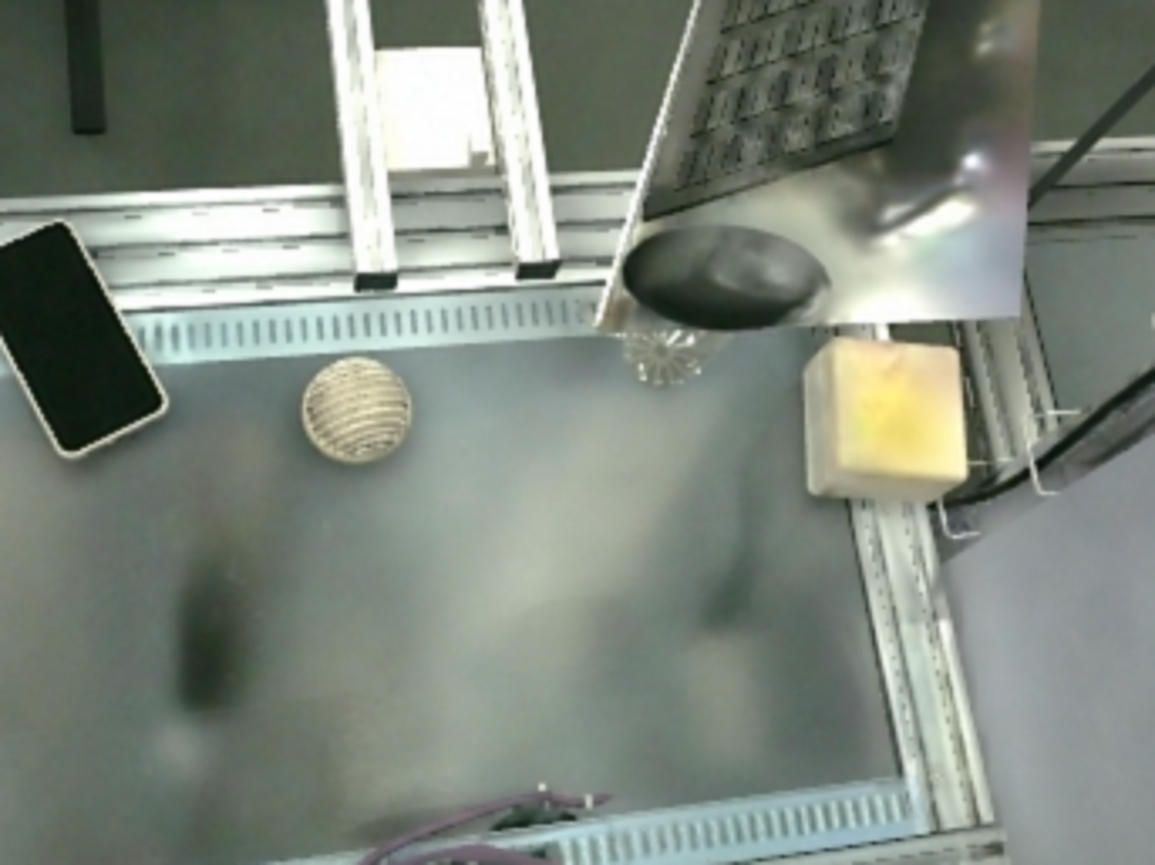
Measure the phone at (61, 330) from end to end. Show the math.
Actual span ≈ 16.1 cm
Endpoints: (12, 239), (118, 437)
Apparent span = √((118 - 12)² + (437 - 239)²) = 225 px
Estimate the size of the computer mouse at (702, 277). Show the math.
Actual span ≈ 10.6 cm
Endpoints: (622, 277), (828, 277)
Apparent span = 828 - 622 = 206 px
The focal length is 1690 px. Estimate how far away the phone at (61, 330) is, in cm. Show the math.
Distance from the camera = focal length × actual span / apparent span = 1690 × 16.1 / 225 = 120.9 cm
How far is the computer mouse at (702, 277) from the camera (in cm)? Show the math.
Distance from the camera = focal length × actual span / apparent span = 1690 × 10.6 / 206 = 87.0 cm
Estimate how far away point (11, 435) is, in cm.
112.4
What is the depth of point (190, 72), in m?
2.085
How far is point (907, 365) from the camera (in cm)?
120.3
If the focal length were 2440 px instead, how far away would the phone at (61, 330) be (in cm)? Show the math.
Distance from the camera = focal length × actual span / apparent span = 2440 × 16.1 / 225 = 174.6 cm
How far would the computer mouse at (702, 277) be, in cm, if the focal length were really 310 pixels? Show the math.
Distance from the camera = focal length × actual span / apparent span = 310 × 10.6 / 206 = 16.0 cm
